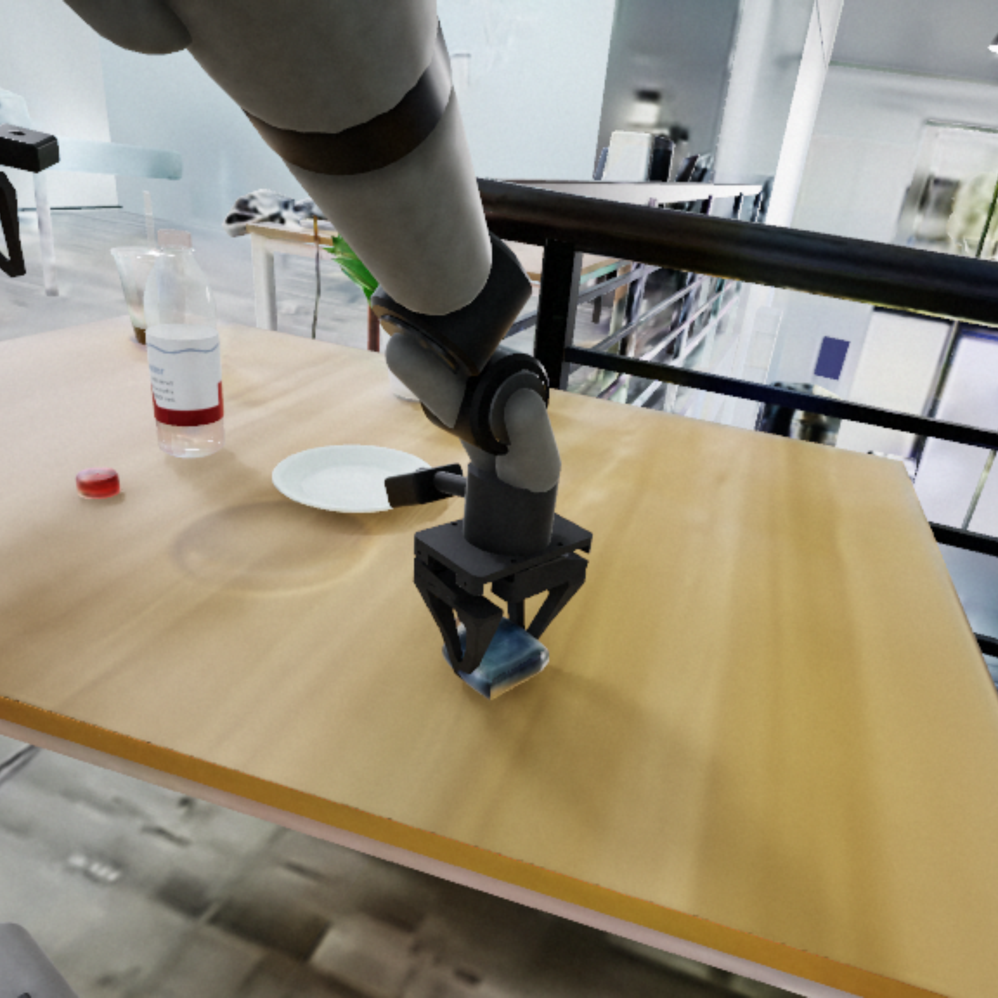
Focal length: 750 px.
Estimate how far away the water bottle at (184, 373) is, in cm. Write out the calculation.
Physical size ≈ 21.3 cm
Edges: (174, 228), (191, 457)
Size in pixels = √((191 − 174)² + (457 − 228)²) = 230 px
Distance from the camera = focal length × physical size / size in pixels = 750 × 21.3 / 230 = 69.5 cm
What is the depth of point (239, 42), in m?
0.17
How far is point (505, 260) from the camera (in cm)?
35.7
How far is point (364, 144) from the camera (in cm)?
21.3
